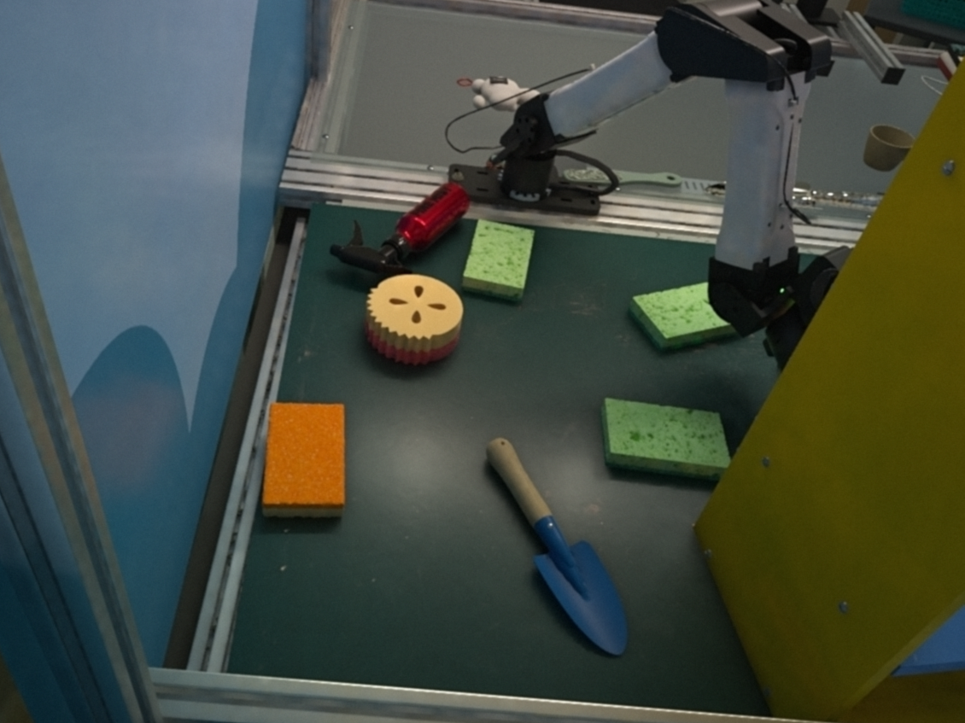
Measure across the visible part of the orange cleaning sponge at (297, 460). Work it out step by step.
Actual span ≈ 6.8 cm
Endpoints: (265, 460), (344, 460)
Span in pixels = 344 - 265 = 79 px
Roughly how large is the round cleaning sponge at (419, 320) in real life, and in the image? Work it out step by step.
Actual span ≈ 9.9 cm
Endpoints: (365, 312), (460, 326)
Span in pixels = √((460 - 365)² + (326 - 312)²) = 96 px
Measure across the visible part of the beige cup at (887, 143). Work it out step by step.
Actual span ≈ 7.3 cm
Endpoints: (875, 169), (896, 127)
Span in pixels = √((896 - 875)² + (169 - 127)²) = 47 px
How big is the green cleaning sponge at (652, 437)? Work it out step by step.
Actual span ≈ 11.8 cm
Endpoints: (602, 431), (727, 447)
Span in pixels = √((727 - 602)² + (447 - 431)²) = 126 px
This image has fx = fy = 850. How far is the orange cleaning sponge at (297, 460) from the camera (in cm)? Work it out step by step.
Distance from the camera = focal length · actual span / span in pixels = 850 · 6.8 / 79 = 73.2 cm
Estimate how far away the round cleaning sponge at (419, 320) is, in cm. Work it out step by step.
Distance from the camera = focal length · actual span / span in pixels = 850 · 9.9 / 96 = 87.7 cm
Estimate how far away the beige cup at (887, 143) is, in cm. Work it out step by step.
Distance from the camera = focal length · actual span / span in pixels = 850 · 7.3 / 47 = 132.0 cm
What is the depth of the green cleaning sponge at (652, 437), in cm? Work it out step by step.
Distance from the camera = focal length · actual span / span in pixels = 850 · 11.8 / 126 = 79.6 cm
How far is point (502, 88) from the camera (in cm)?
127.0
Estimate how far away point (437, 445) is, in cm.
80.2
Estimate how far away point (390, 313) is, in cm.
87.2
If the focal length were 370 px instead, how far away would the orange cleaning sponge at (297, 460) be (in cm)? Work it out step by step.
Distance from the camera = focal length · actual span / span in pixels = 370 · 6.8 / 79 = 31.8 cm
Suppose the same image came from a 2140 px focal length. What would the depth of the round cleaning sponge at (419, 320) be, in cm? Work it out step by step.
Distance from the camera = focal length · actual span / span in pixels = 2140 · 9.9 / 96 = 220.7 cm
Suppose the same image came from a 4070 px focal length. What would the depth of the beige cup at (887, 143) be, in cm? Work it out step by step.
Distance from the camera = focal length · actual span / span in pixels = 4070 · 7.3 / 47 = 632.1 cm
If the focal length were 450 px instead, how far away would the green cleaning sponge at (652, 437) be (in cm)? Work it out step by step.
Distance from the camera = focal length · actual span / span in pixels = 450 · 11.8 / 126 = 42.1 cm
